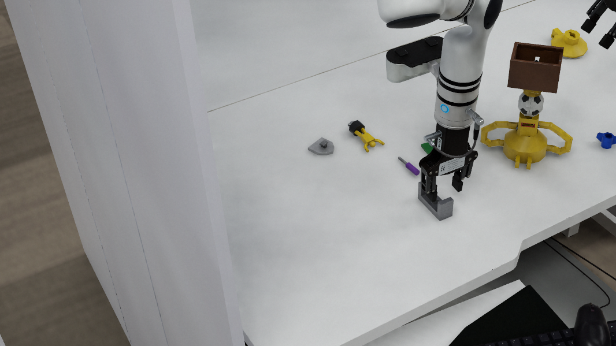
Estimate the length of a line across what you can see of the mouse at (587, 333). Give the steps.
Actual size ≈ 5.1 cm
Endpoints: (573, 337), (608, 329)
Size in the image = sqrt((608 - 573)^2 + (337 - 329)^2) = 36 px
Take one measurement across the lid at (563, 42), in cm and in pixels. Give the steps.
Actual size ≈ 7.2 cm
Endpoints: (550, 41), (586, 45)
Size in the image = sqrt((586 - 550)^2 + (45 - 41)^2) = 36 px
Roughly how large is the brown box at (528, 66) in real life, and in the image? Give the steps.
Actual size ≈ 7.8 cm
Endpoints: (509, 64), (560, 70)
Size in the image = sqrt((560 - 509)^2 + (70 - 64)^2) = 51 px
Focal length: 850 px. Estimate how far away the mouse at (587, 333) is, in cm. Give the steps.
Depth = focal length * actual size / size in the image = 850 * 5.1 / 36 = 120.4 cm
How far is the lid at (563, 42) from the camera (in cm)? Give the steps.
Depth = focal length * actual size / size in the image = 850 * 7.2 / 36 = 170.0 cm
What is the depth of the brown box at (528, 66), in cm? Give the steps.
Depth = focal length * actual size / size in the image = 850 * 7.8 / 51 = 130.0 cm
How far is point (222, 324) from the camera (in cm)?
103.3
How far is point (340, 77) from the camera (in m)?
1.642
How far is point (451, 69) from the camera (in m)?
1.113
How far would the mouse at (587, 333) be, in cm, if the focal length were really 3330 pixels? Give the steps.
Depth = focal length * actual size / size in the image = 3330 * 5.1 / 36 = 471.8 cm
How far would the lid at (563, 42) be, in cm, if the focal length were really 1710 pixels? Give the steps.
Depth = focal length * actual size / size in the image = 1710 * 7.2 / 36 = 342.0 cm
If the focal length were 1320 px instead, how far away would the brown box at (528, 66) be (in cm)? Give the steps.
Depth = focal length * actual size / size in the image = 1320 * 7.8 / 51 = 201.9 cm
